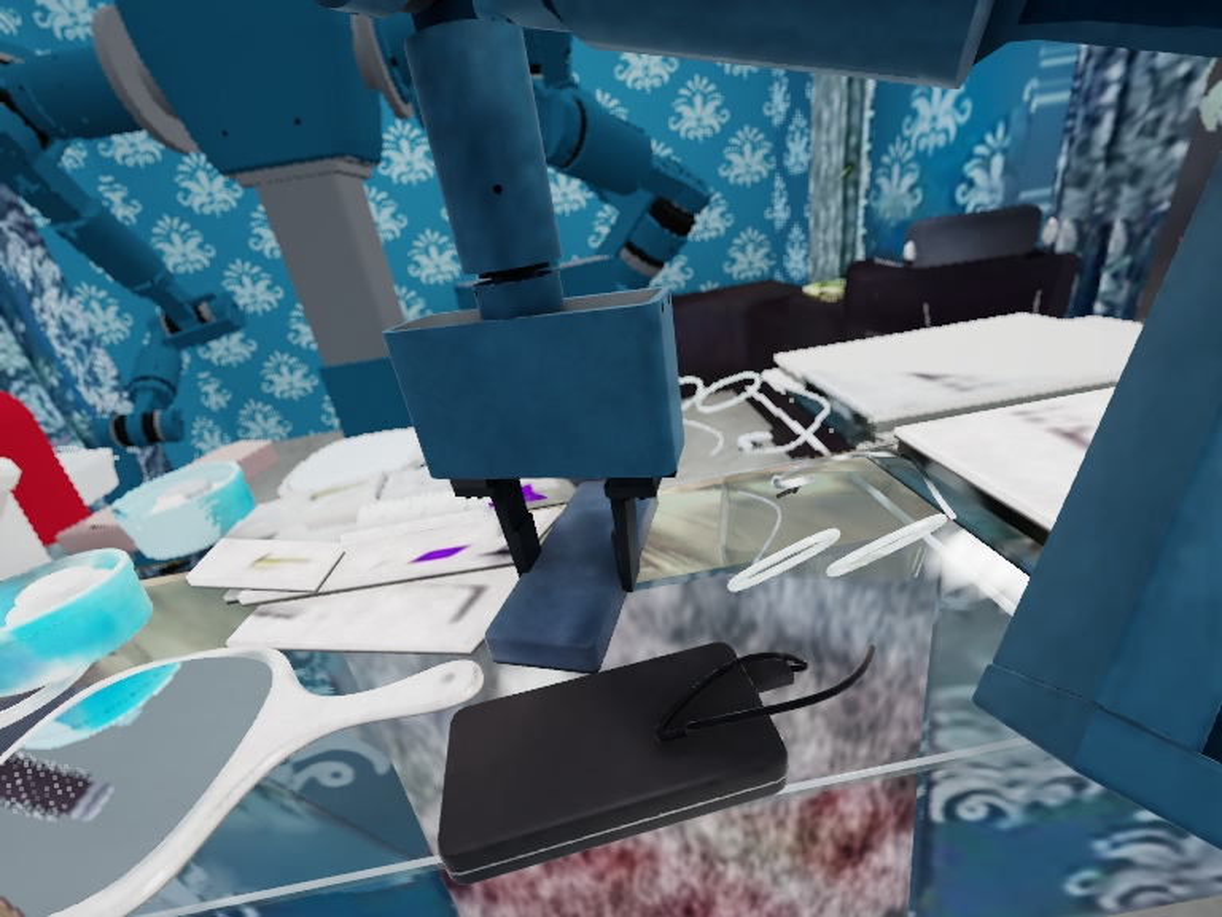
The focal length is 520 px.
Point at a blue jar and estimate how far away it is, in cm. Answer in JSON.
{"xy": [86, 613], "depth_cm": 32.6}
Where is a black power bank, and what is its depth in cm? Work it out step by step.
Position in the image: (618, 779)
Edge pixels: (440, 803), (857, 681)
Size in pixels = √((857 - 440)² + (803 - 681)²) = 434 px
Physical size ≈ 16.9 cm
Depth = focal length × physical size / size in pixels = 520 × 16.9 / 434 = 20.2 cm
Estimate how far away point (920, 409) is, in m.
0.433
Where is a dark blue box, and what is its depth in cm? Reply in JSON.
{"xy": [575, 604], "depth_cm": 28.9}
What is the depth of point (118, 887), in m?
0.204
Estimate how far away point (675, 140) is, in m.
0.333
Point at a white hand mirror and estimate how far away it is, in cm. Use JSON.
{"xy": [78, 822], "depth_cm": 23.2}
